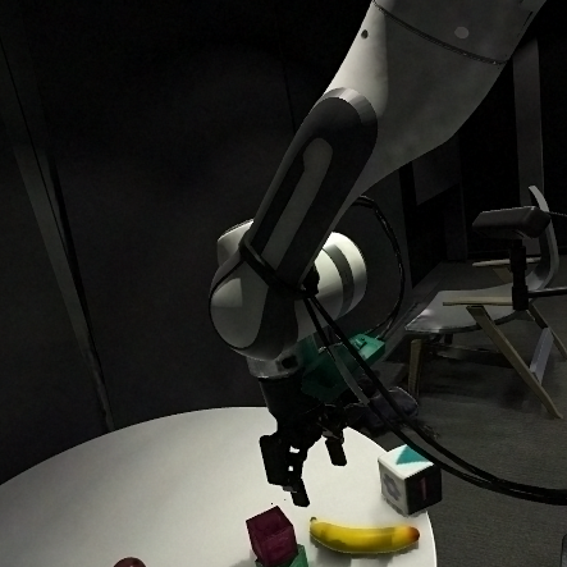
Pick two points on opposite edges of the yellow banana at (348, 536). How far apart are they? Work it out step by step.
Actual size ~ 15.8 cm
Opposite edges: (311, 533), (413, 542)
Apparent size = sqrt((413 - 311)**2 + (542 - 533)**2) = 102 px
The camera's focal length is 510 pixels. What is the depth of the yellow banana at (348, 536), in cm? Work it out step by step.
Depth = focal length * actual size / apparent size = 510 * 15.8 / 102 = 79.0 cm
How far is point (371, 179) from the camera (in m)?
0.386
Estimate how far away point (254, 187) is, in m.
2.255
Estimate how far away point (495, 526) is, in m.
1.776
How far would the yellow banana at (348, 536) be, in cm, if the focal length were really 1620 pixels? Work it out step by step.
Depth = focal length * actual size / apparent size = 1620 * 15.8 / 102 = 250.9 cm
